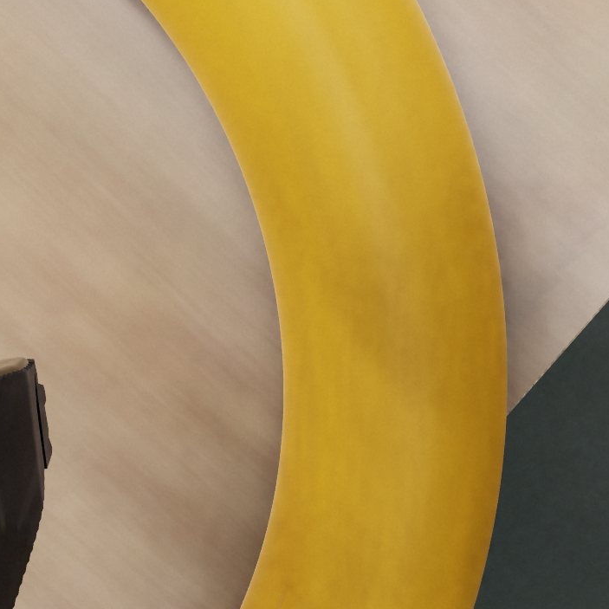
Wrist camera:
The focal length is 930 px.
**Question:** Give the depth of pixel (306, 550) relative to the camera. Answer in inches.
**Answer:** It's 6.0 inches away.

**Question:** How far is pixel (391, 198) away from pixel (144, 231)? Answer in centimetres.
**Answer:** Best guess: 6.4 centimetres.

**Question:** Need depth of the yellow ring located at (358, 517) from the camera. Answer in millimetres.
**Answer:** Depth: 148 millimetres.

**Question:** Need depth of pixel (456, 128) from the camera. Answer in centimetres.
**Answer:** Estimated at 15.1 centimetres.

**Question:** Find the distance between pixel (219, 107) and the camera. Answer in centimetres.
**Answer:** Somewhere near 15.6 centimetres.

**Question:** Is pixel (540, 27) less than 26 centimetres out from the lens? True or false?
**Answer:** true

